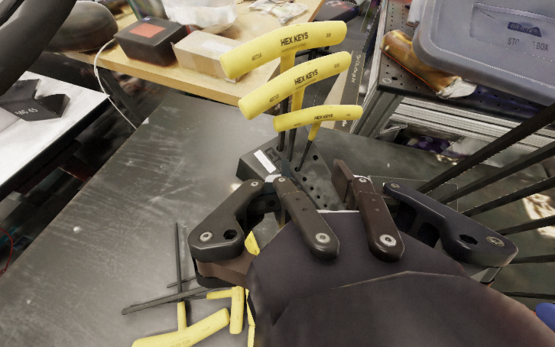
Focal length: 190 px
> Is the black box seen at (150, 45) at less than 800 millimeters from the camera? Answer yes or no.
yes
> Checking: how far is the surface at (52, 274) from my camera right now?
245 millimeters
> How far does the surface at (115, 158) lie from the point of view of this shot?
336 millimeters
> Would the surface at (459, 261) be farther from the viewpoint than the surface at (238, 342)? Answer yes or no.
no
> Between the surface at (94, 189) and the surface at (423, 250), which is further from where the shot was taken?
the surface at (94, 189)
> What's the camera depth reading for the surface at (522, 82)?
271 millimeters
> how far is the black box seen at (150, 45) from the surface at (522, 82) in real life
650 millimeters
